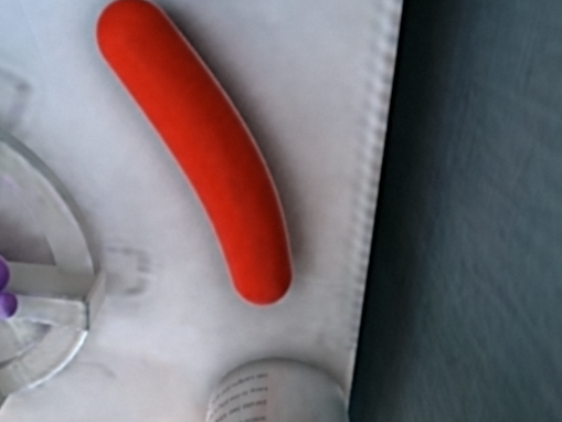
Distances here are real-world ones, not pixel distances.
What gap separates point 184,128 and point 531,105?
9.6cm

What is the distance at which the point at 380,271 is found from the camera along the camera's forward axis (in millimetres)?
324

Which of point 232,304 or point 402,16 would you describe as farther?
point 402,16

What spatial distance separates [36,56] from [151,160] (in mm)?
49

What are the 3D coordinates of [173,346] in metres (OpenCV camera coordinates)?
(-0.045, 0.057, 0.222)

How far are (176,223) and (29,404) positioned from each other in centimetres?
11.6

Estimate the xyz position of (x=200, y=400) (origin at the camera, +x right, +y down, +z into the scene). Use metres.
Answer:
(-0.036, 0.084, 0.234)

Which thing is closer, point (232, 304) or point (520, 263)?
point (520, 263)

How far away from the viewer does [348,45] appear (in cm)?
17.2

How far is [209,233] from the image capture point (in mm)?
200

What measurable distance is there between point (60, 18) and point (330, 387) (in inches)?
6.68

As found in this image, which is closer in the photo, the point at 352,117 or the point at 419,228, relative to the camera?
the point at 352,117

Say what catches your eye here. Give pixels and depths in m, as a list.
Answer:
- red sausage (258,278): 0.180 m

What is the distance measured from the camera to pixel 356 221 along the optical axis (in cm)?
19.8

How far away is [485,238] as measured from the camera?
17.1cm

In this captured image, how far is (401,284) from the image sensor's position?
10.73 inches

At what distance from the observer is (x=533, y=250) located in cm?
13.9

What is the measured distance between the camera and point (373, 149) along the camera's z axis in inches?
7.33
